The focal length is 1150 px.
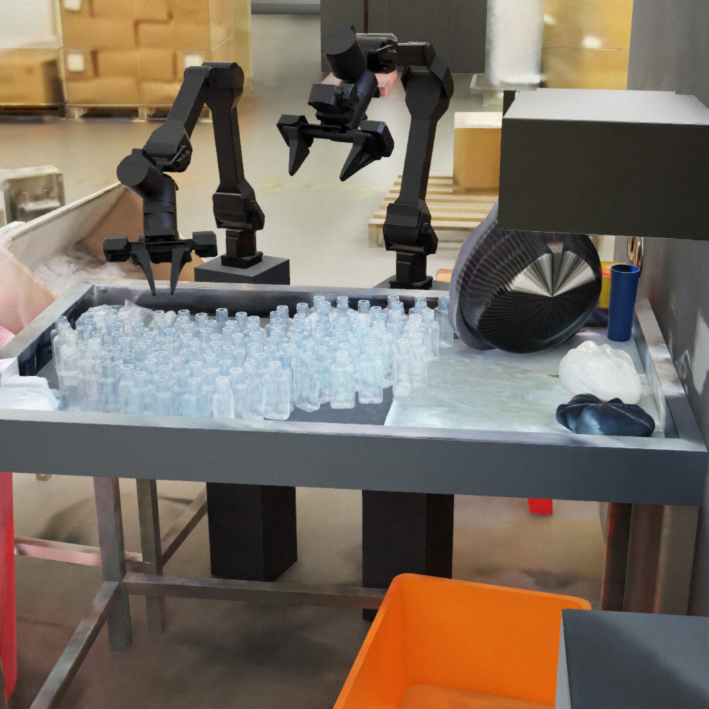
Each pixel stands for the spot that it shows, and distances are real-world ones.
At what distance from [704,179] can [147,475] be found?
798 millimetres

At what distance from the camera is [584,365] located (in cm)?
163.2

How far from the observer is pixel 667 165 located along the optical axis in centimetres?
142.1

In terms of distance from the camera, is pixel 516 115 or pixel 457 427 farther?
pixel 457 427

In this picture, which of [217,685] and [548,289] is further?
[217,685]

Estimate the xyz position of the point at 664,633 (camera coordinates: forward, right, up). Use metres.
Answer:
(1.024, 0.275, -0.248)

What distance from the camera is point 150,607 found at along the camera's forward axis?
7.669 ft

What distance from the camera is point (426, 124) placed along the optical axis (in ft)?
6.857

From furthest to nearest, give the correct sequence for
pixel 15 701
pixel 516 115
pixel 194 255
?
pixel 194 255, pixel 15 701, pixel 516 115

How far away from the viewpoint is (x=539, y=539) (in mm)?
2712

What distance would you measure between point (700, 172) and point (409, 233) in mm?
747

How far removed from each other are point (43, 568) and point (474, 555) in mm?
978

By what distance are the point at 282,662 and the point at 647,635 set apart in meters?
1.357

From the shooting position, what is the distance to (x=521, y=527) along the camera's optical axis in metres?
2.765

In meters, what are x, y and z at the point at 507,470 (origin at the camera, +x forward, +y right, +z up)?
(1.443, 0.192, -0.145)

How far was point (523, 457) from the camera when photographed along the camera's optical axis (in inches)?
56.47

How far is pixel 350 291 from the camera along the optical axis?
1997 millimetres

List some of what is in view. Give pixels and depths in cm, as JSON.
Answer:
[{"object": "clear bottle", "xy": [224, 395], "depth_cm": 153.2}, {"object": "black fan", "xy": [541, 288], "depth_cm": 173.3}]
